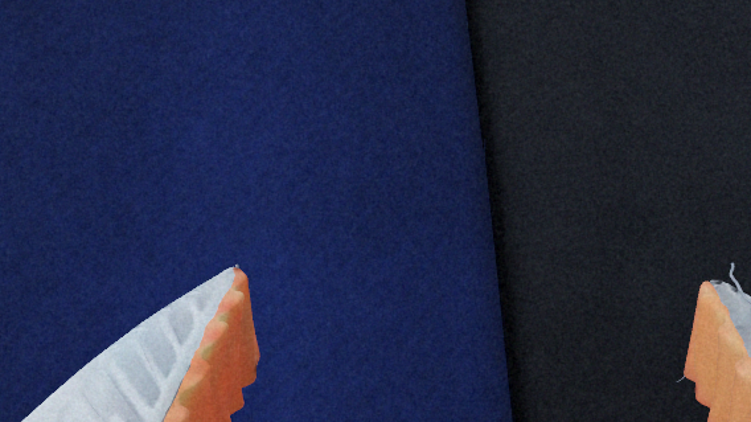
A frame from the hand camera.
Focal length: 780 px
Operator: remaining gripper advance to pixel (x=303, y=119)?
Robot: ~8.5 cm.
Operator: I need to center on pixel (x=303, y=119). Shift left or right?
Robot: Left.
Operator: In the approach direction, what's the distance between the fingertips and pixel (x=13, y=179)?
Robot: ~6.2 cm.
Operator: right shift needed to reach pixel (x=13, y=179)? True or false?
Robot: False.
